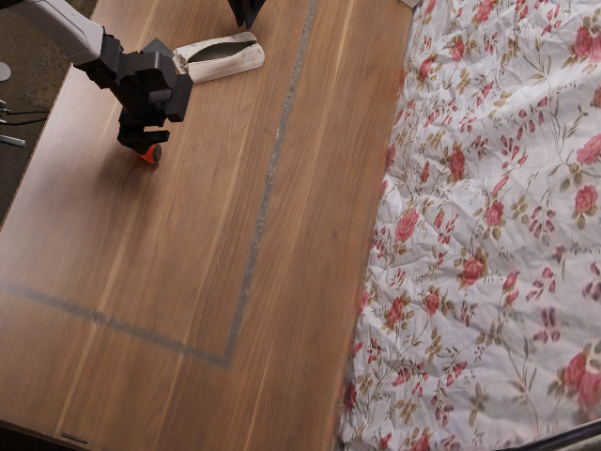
Question: Find the real distance, not the image one, between the point at [16, 275] and the pencil case at [240, 55]. Give it in m. Leave out the unit.
Answer: 0.70

Question: Distance from camera to the pencil case at [240, 55]: does it exceed 0.9 m?
Answer: Yes.

Question: Using depth, how far is the point at [355, 182] from the point at [308, 23], in m? Leave out the unit.
Answer: 0.42

Question: Of the two, the point at [97, 203] and the point at [330, 116], which one is farther back?
Answer: point at [330, 116]

Question: Which is the closer of the two, the point at [308, 23] or the point at [16, 275]?
Answer: point at [16, 275]

